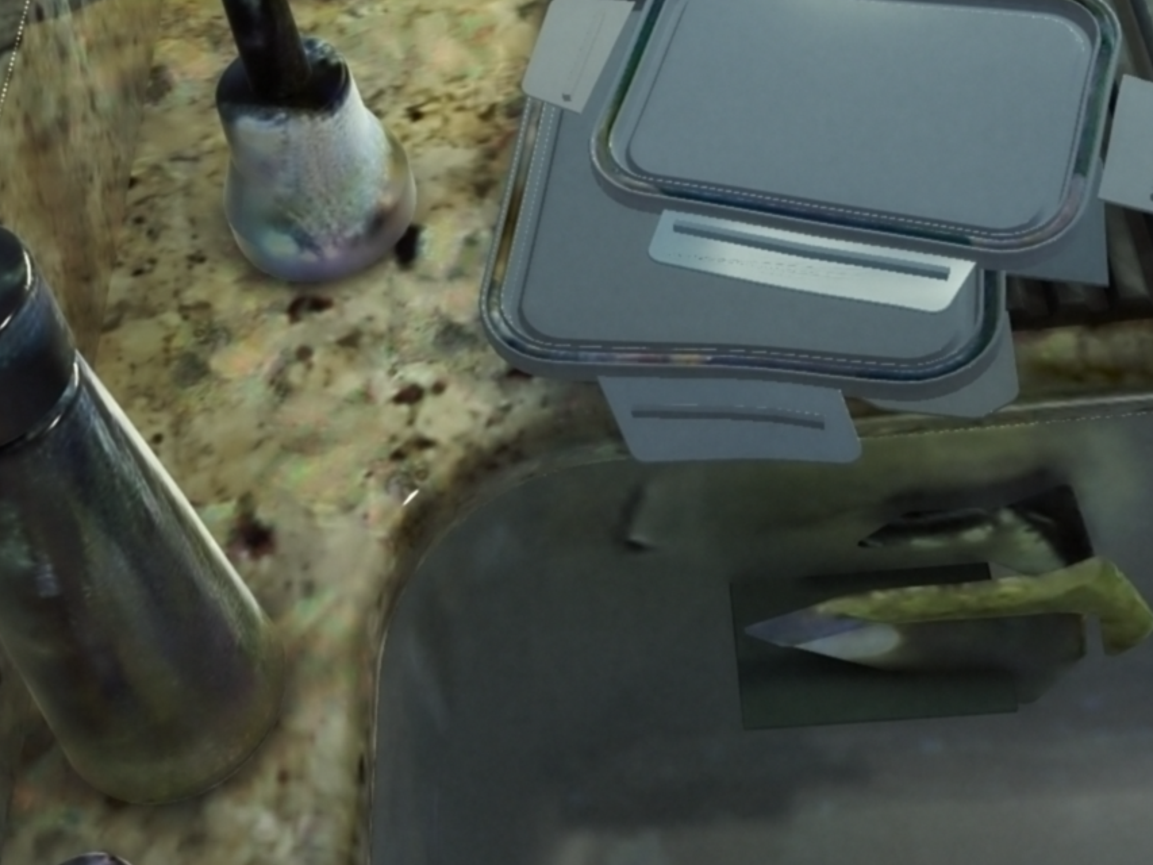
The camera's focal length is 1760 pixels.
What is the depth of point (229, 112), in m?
0.63
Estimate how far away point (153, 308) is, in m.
0.67
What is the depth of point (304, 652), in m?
0.56
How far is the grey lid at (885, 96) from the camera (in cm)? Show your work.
Physical size ≈ 17.1 cm
Opposite edges: (622, 57), (1104, 130)
Apparent size = √((1104 − 622)² + (130 − 57)²) = 487 px
Distance from the camera = focal length × physical size / apparent size = 1760 × 17.1 / 487 = 61.8 cm
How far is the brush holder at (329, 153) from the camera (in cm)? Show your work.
Physical size ≈ 6.7 cm
Opposite edges: (224, 187), (393, 133)
Apparent size = √((393 − 224)² + (187 − 133)²) = 177 px
Distance from the camera = focal length × physical size / apparent size = 1760 × 6.7 / 177 = 66.6 cm
